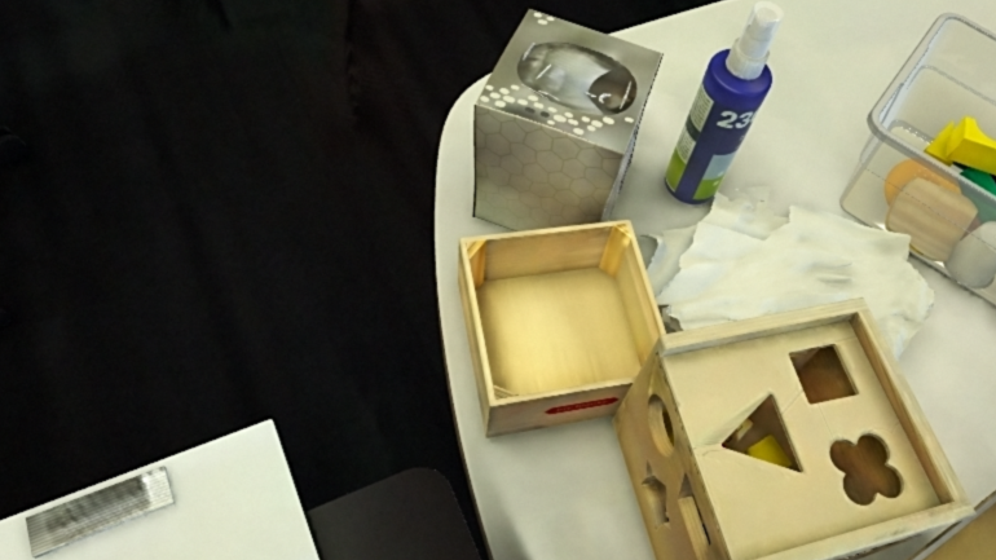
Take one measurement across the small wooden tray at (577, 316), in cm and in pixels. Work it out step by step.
Real span ≈ 14.4 cm
Edges: (547, 229), (582, 421)
Span in the image = sqrt((582 - 547)^2 + (421 - 229)^2) = 195 px
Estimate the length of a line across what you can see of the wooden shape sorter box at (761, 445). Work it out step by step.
Real span ≈ 19.0 cm
Edges: (632, 486), (915, 398)
Span in the image = sqrt((915 - 632)^2 + (486 - 398)^2) = 296 px
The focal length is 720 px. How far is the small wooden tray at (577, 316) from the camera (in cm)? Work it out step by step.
Depth = focal length * real span / span in the image = 720 * 14.4 / 195 = 53.2 cm
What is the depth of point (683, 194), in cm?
64.1
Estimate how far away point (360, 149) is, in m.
1.561
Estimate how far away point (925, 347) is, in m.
0.616
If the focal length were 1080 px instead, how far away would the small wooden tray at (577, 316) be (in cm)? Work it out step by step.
Depth = focal length * real span / span in the image = 1080 * 14.4 / 195 = 79.8 cm
